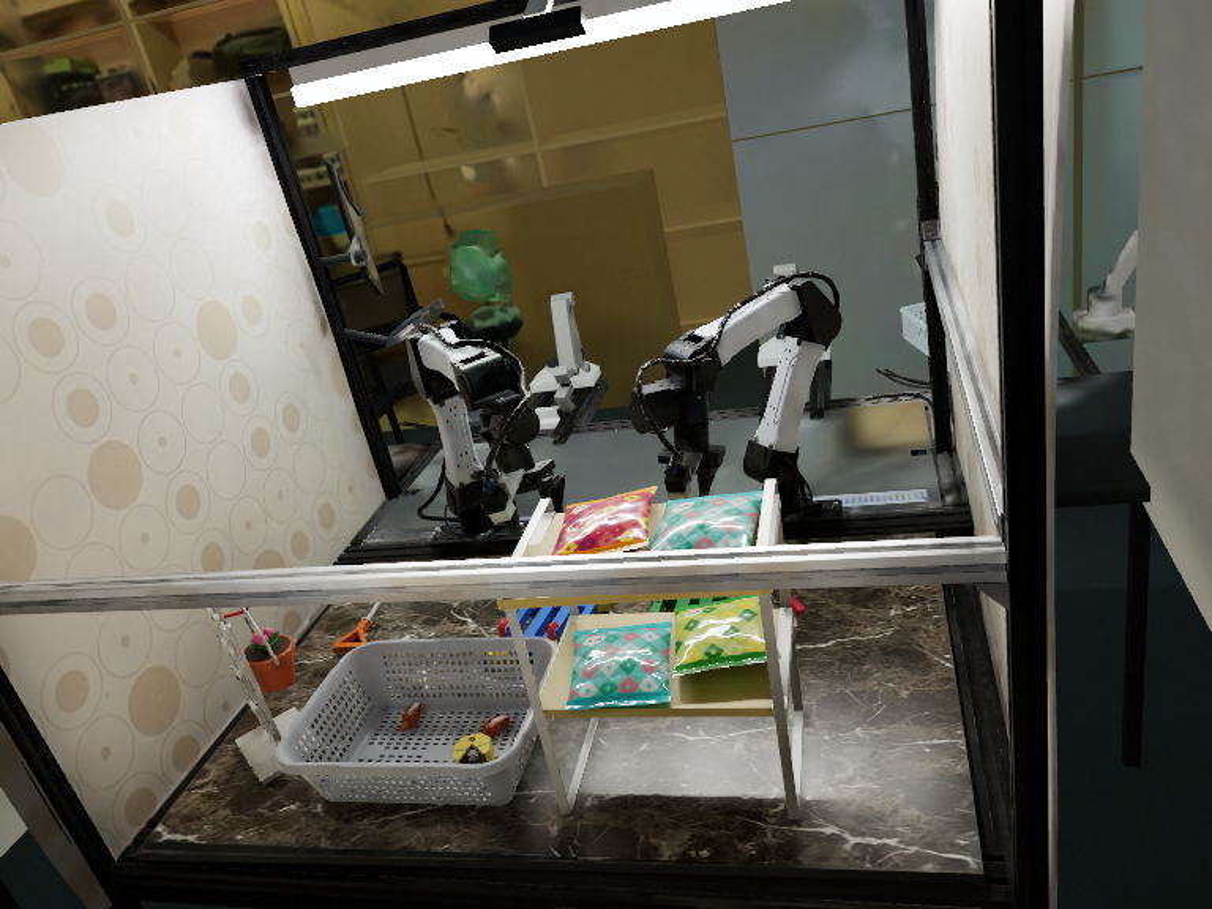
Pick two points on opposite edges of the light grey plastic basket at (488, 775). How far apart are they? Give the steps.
Actual span ~ 24.9 cm
Edges: (406, 639), (406, 803)
Span in the image = 803 - 639 = 164 px
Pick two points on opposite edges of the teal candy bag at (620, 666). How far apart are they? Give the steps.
Actual span ~ 11.8 cm
Edges: (573, 670), (669, 662)
Span in the image = sqrt((669 - 573)**2 + (670 - 662)**2) = 96 px
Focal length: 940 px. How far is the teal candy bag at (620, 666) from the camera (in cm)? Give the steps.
Depth = focal length * actual span / span in the image = 940 * 11.8 / 96 = 115.5 cm
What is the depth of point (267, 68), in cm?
179.2
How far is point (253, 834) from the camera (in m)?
1.29
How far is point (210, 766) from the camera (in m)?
1.43
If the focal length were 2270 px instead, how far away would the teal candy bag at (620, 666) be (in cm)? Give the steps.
Depth = focal length * actual span / span in the image = 2270 * 11.8 / 96 = 279.0 cm
